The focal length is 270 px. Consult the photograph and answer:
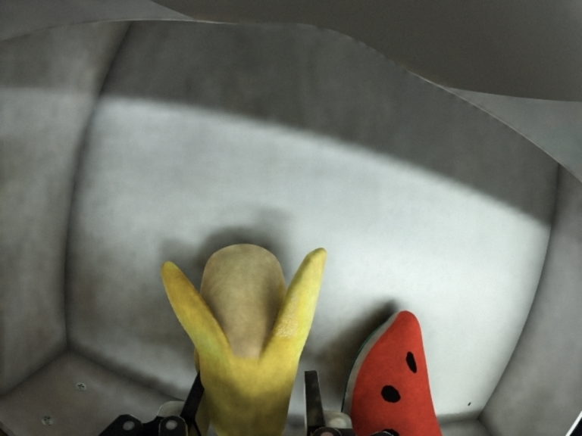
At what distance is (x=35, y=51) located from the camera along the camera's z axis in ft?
0.237

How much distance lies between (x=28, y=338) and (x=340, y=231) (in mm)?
213

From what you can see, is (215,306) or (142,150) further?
(142,150)

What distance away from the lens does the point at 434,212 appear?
15.1 centimetres

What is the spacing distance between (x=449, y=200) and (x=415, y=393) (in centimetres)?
11.5

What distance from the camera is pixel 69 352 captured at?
14.2cm

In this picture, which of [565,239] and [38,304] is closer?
[38,304]

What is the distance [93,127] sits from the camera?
13.8cm

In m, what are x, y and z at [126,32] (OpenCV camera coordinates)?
(-0.117, -0.132, 0.135)

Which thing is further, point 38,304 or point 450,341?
point 450,341

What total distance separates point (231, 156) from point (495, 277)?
198 millimetres

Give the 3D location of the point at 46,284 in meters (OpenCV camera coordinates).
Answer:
(-0.161, 0.044, 0.123)

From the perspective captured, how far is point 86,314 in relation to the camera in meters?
0.144

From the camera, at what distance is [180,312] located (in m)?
0.105

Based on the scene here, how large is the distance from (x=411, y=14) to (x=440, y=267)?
170 mm

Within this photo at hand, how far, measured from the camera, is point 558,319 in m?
0.126

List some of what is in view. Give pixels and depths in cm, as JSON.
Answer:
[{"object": "yellow banana", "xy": [248, 347], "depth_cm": 9.3}]

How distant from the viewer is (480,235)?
6.03 inches
